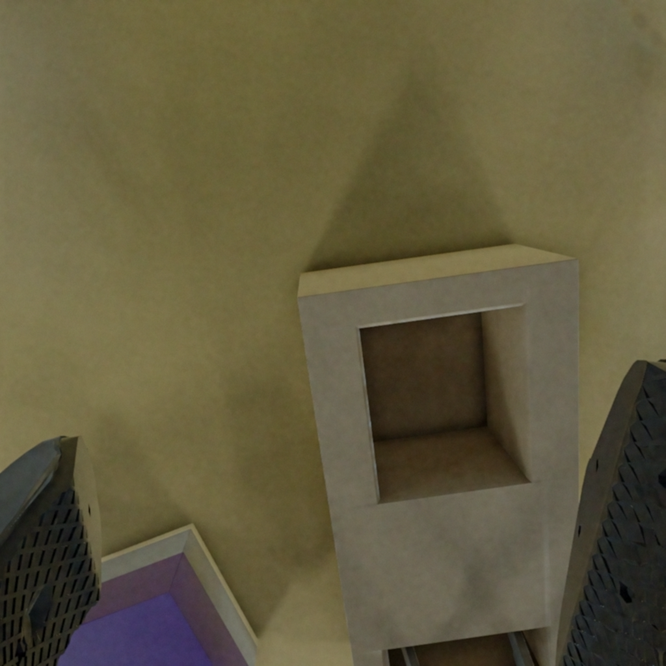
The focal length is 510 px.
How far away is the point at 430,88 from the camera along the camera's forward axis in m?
0.151

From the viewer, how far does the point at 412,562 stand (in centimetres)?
14.6

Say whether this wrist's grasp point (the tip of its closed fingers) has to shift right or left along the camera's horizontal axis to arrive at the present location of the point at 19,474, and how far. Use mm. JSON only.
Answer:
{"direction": "left", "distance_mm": 42}

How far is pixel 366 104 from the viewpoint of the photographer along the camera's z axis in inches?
5.95

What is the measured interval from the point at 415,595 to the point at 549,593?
0.040 meters

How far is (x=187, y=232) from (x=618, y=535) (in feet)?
0.450

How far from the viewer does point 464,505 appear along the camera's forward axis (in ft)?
0.465

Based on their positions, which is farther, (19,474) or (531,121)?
(531,121)

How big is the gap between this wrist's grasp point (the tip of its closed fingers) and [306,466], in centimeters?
9.7

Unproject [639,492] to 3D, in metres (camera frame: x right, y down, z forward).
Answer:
(0.036, 0.019, 0.060)

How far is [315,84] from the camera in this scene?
14.9cm

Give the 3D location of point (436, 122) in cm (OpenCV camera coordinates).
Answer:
(3.1, -6.4, 15.3)

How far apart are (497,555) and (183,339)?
0.383ft

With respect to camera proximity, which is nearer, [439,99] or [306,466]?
[439,99]

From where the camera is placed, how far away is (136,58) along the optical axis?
0.145m

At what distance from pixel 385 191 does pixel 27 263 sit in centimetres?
11.4

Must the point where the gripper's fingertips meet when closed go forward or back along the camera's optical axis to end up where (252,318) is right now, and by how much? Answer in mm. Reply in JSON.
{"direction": "forward", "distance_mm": 78}

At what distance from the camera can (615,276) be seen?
0.168 metres

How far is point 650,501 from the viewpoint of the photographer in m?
0.058

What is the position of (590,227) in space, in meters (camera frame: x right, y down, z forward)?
(0.083, -0.034, 0.164)

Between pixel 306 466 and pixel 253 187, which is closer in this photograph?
pixel 253 187

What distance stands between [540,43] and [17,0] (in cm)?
14.8

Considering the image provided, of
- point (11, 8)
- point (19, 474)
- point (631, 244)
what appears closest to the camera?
point (19, 474)

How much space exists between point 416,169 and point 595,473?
0.109 metres

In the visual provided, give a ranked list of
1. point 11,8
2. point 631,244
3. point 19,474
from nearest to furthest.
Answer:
point 19,474, point 11,8, point 631,244

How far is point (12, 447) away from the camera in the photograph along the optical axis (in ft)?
0.574

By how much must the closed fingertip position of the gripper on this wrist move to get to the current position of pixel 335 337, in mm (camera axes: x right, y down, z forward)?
(-1, -19, 39)
